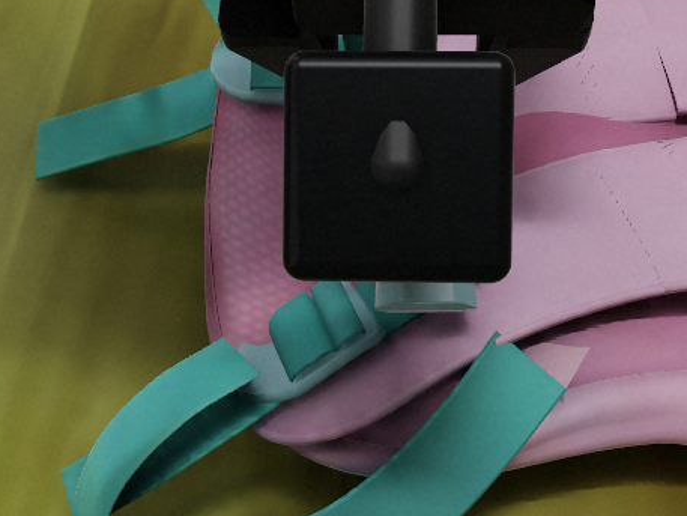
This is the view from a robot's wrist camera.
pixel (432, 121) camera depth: 17.2 centimetres
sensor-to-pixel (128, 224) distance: 36.4 centimetres
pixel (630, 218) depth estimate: 27.9 centimetres
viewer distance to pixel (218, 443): 25.8 centimetres
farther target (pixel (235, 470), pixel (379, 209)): pixel (235, 470)
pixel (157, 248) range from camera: 35.6 centimetres
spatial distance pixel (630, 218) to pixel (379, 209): 13.1 centimetres
